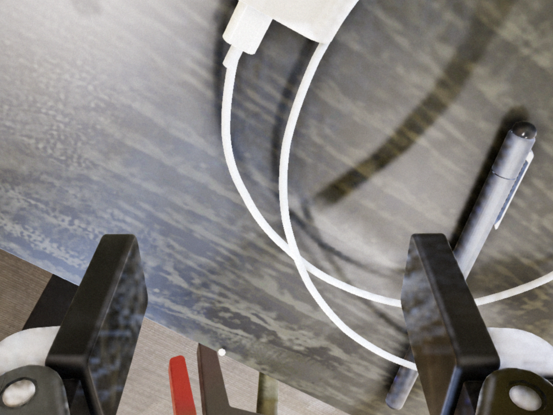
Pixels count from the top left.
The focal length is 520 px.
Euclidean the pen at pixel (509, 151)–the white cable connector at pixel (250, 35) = 94 mm
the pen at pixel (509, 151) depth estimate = 171 mm
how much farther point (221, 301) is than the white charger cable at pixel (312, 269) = 31 mm
